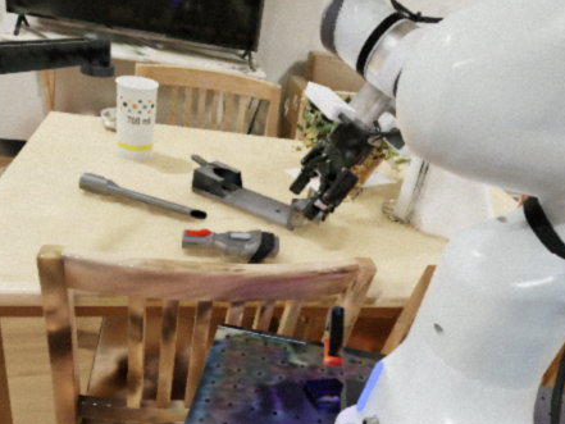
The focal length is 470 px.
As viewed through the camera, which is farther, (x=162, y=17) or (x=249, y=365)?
(x=162, y=17)

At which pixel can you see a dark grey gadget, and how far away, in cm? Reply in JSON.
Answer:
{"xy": [218, 178], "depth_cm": 99.0}

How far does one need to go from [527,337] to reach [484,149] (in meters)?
0.14

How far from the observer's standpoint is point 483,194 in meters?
1.01

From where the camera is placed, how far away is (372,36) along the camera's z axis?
1.965 feet

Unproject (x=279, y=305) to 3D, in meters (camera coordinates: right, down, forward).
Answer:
(-0.003, 0.156, 0.784)

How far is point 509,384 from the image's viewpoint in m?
0.34

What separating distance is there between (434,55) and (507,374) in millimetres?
236

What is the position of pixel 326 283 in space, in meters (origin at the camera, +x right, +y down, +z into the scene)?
(0.066, 0.107, 0.693)

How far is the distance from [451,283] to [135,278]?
1.383 feet

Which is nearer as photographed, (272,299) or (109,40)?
(109,40)

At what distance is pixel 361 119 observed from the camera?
0.70 meters

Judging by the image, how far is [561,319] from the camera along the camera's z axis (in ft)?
1.02

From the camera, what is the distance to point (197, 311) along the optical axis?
26.46 inches

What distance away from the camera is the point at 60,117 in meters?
1.27

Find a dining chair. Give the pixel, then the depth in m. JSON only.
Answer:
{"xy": [246, 89], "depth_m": 1.591}

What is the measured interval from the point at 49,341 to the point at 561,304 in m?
0.66

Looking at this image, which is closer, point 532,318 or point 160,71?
point 532,318

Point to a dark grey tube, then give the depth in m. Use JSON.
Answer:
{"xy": [87, 182], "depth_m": 0.936}

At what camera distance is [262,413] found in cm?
51.5

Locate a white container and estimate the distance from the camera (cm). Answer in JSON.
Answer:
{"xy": [130, 95], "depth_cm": 104.4}
